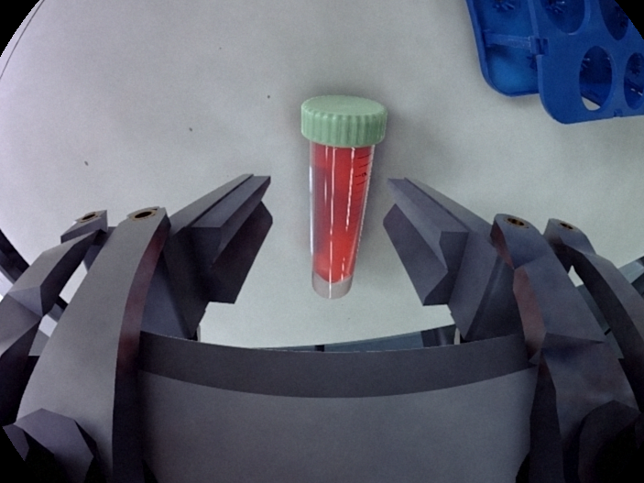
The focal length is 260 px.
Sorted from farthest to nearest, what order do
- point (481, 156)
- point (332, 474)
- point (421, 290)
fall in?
point (481, 156)
point (421, 290)
point (332, 474)

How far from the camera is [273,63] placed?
94 millimetres

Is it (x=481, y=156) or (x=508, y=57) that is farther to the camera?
(x=481, y=156)

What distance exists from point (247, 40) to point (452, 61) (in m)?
0.092

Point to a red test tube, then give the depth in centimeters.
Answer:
(334, 259), 13.7 centimeters

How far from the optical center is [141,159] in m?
0.124

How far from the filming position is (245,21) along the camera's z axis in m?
0.079

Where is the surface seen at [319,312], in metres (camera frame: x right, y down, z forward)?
(-0.003, 0.066, 0.231)

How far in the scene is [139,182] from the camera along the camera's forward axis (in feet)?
0.444

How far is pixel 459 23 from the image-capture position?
2.89 inches

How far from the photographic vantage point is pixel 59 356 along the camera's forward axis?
1.2 cm

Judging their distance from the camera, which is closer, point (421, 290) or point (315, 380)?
point (315, 380)

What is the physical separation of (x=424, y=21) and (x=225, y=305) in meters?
0.257

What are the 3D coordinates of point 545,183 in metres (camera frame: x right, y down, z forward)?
(0.151, -0.039, 0.126)

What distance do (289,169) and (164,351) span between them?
12.1cm

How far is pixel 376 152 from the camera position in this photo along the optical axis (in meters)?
0.124

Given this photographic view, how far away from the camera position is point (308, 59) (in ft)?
0.303

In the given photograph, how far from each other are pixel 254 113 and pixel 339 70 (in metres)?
0.045
